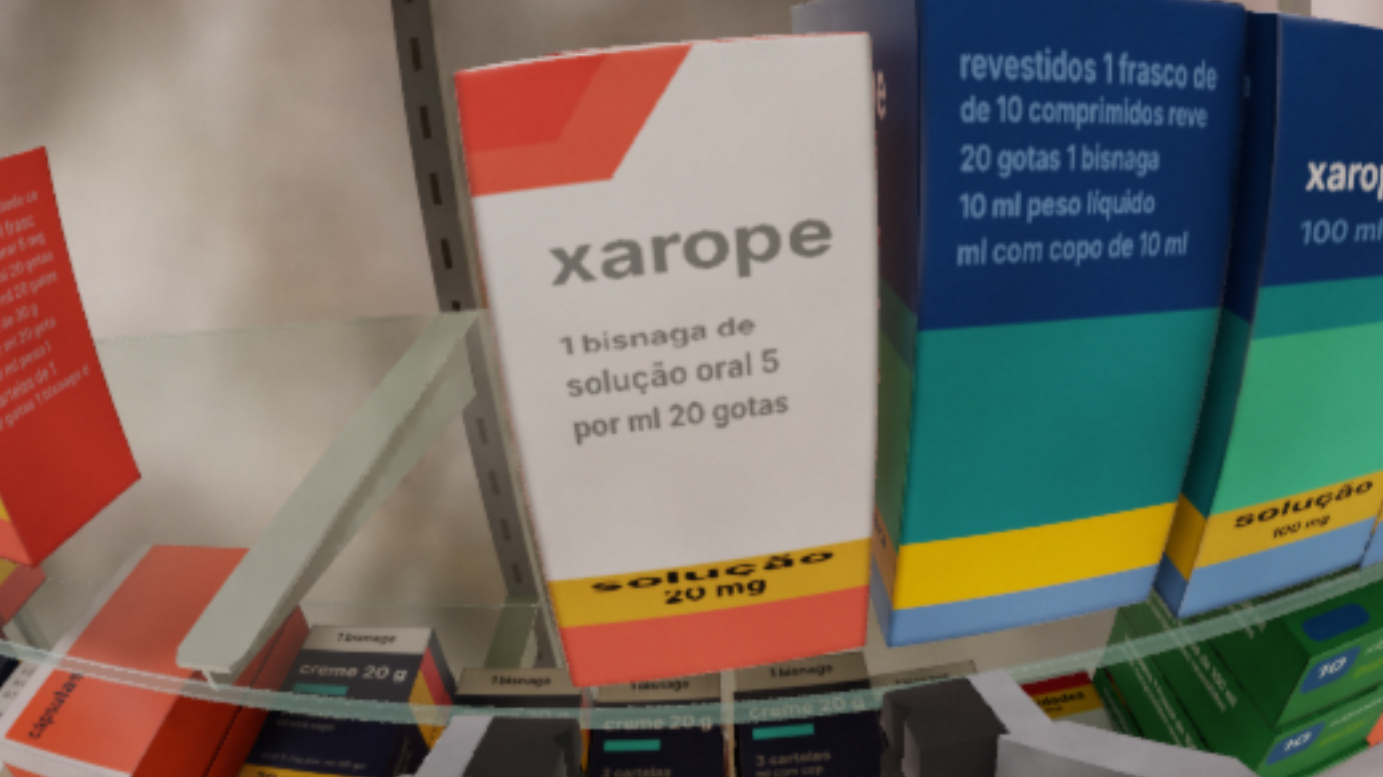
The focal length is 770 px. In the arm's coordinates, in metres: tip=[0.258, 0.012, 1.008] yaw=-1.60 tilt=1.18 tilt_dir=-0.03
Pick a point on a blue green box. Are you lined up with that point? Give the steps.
Blue green box: pixel (1317, 328)
Spot straight below the gripper: below the picture
Error right in the picture ≈ 0.120 m
Error up in the picture ≈ 0.045 m
Picture right, in the arm's axes = (cos(yaw), sin(yaw)) = (cos(-1.60), sin(-1.60)) = (-0.029, -1.000)
Picture up, in the arm's axes = (-sin(yaw), cos(yaw)) = (1.000, -0.029)
Move = error right × picture right + error up × picture up = 0.120 × (-0.029, -1.000) + 0.045 × (1.000, -0.029) = (0.042, -0.121) m
New position = tip + move = (0.258, 0.012) + (0.042, -0.121) = (0.300, -0.109) m
Length of the move = √(0.042² + (-0.121)²) = 0.128 m
Lined up (within 0.02 m)? 0.128 ≥ 0.02, so no
